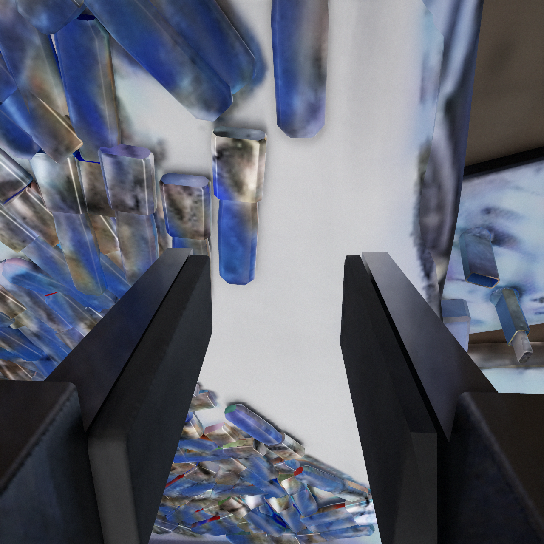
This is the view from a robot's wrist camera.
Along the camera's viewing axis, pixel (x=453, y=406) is 4 cm out.
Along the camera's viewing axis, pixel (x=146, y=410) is 4 cm out.
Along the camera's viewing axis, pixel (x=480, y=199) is 28 cm out.
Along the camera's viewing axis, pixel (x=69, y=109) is 11 cm out.
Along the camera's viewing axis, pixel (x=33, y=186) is 13 cm out.
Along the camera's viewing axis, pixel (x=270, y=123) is 11 cm out.
